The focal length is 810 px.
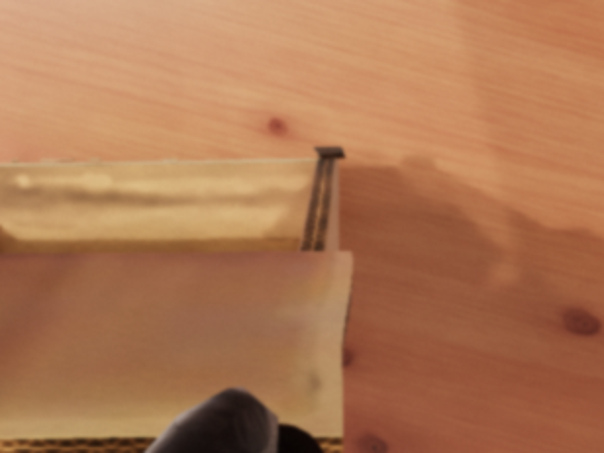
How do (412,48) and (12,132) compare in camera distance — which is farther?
(12,132)

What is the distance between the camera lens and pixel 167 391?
0.129 meters

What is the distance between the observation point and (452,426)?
1.276 ft

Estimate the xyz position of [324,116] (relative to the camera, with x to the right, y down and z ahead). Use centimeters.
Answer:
(1.0, -4.7, 34.3)

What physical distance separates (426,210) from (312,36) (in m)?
0.090

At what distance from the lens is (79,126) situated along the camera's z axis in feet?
1.151

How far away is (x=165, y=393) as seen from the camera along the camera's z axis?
12.9cm

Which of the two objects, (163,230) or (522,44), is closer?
(163,230)

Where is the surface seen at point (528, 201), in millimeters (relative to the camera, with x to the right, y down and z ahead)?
(100, -11, 349)

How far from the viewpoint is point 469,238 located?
1.170 feet

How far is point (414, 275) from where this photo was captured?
0.364m

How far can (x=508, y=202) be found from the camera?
0.350 m

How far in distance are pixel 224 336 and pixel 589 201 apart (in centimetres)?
24.7

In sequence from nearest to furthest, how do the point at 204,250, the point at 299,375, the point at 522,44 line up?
the point at 299,375 < the point at 204,250 < the point at 522,44

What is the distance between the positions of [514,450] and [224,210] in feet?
0.677

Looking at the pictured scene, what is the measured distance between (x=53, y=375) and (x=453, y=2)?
243 millimetres

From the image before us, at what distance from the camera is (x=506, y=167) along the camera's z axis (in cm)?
34.5

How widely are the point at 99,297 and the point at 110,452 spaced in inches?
1.92

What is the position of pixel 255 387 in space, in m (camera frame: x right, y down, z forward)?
(-0.007, 0.025, 0.129)

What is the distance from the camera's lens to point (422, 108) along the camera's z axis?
0.339 meters

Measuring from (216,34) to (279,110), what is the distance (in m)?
0.040

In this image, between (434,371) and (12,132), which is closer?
(12,132)

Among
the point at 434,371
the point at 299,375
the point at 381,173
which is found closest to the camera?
the point at 299,375
